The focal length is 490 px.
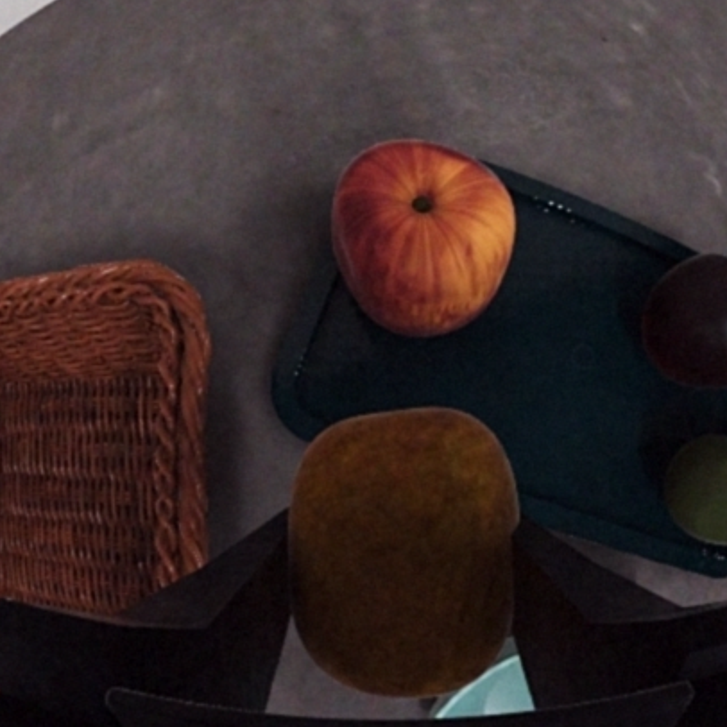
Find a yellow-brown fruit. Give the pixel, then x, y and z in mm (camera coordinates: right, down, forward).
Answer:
[441, 607], at (15, 47, 86)

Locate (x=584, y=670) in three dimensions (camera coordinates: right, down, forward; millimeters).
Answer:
(36, 50, 63)

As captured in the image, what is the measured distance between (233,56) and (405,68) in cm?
11.2

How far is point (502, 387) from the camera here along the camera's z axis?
8.64 inches

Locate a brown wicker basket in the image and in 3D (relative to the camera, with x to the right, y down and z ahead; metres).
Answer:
(85, 323), at (-0.122, -0.019, 0.191)

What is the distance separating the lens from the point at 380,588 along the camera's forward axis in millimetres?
88

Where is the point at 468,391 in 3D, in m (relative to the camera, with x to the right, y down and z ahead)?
(0.048, 0.013, 0.220)

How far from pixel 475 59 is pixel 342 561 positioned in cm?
29.0

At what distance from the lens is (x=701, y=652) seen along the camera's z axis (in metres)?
0.038

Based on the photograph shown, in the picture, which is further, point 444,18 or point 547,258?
point 444,18

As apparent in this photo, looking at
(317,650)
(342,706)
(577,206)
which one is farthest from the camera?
(577,206)

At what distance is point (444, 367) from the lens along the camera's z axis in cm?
22.3

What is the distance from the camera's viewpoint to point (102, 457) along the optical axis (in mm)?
219

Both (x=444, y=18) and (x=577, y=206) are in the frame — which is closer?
(x=577, y=206)

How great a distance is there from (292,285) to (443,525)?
171 mm

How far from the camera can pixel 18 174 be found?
0.885 feet

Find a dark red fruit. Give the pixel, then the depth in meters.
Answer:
(702, 323), 0.161 meters

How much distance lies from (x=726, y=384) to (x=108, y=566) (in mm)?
305

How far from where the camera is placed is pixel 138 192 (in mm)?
255

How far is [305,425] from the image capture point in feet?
0.711
